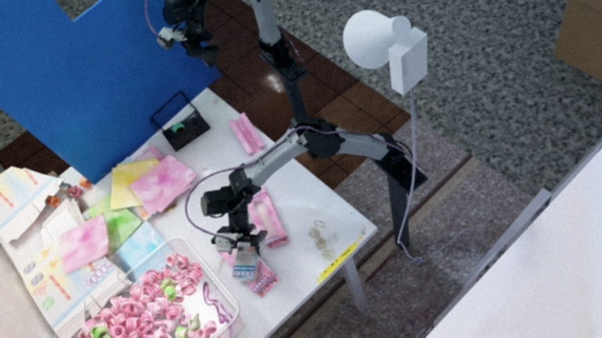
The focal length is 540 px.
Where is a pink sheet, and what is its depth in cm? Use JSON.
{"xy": [91, 247], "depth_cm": 172.0}
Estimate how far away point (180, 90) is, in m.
1.963
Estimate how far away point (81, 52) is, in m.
1.594
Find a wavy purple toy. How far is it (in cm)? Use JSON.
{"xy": [228, 313], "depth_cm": 155.8}
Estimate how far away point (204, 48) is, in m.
1.607
